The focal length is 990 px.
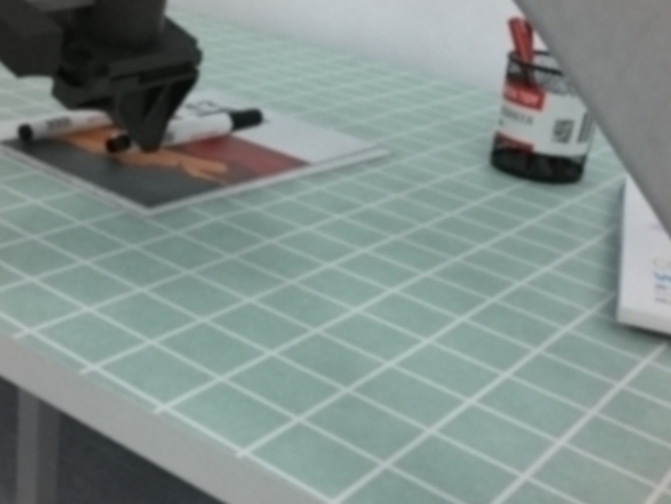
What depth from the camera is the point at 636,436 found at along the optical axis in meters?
0.480

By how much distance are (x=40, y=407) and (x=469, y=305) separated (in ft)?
2.849

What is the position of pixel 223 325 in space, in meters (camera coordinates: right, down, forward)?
(-0.060, 0.039, 0.524)

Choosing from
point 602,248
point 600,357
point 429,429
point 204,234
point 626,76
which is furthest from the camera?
point 602,248

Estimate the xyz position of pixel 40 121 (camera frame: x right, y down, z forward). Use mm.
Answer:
(-228, -101, 752)

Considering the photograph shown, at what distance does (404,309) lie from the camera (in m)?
0.572

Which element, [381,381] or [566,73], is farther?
[381,381]

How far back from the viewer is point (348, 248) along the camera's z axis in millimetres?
648

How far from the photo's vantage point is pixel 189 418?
0.437 m

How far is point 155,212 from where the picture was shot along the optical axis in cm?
65.3

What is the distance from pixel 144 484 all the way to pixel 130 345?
1.149 metres

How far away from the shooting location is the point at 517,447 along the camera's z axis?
45.5cm

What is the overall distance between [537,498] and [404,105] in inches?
26.20

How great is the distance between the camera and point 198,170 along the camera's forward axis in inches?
29.08

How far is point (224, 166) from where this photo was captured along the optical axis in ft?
2.485

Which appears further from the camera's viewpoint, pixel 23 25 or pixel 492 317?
pixel 492 317

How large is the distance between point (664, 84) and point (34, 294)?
0.367 m
